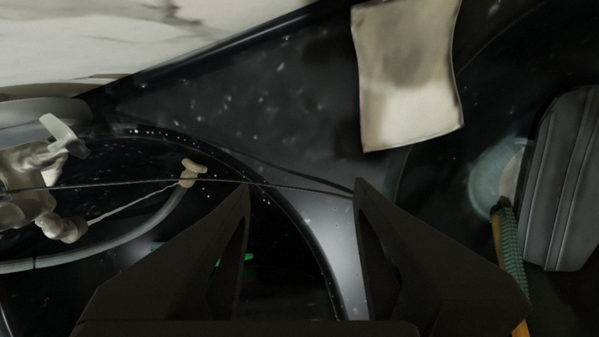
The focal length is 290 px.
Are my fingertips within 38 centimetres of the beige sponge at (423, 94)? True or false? true
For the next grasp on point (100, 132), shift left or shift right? left
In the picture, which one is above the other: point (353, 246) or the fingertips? the fingertips
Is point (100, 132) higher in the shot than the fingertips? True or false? true
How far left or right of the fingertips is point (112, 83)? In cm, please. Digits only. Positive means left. 18.4
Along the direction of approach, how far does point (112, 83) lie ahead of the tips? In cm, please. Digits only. 17.7
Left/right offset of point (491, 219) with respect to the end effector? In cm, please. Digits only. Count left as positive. -28.7
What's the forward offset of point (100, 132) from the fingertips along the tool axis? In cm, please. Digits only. 18.3
